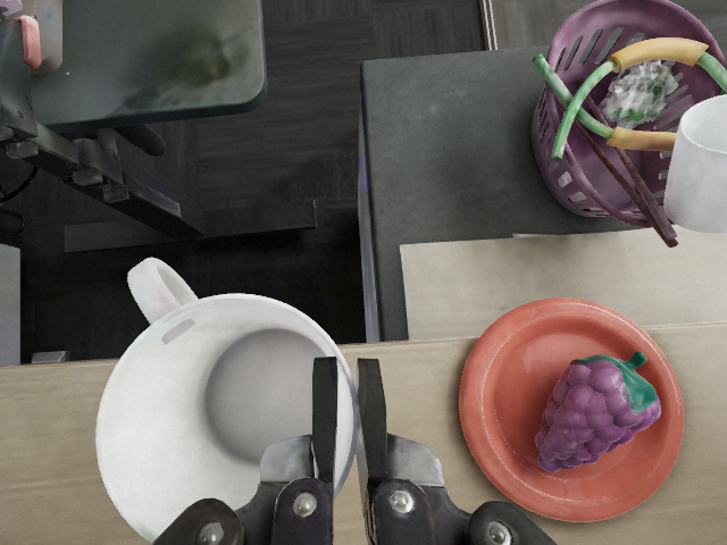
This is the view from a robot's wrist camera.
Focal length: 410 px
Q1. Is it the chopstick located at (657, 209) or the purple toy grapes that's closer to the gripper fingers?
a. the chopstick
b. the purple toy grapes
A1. b

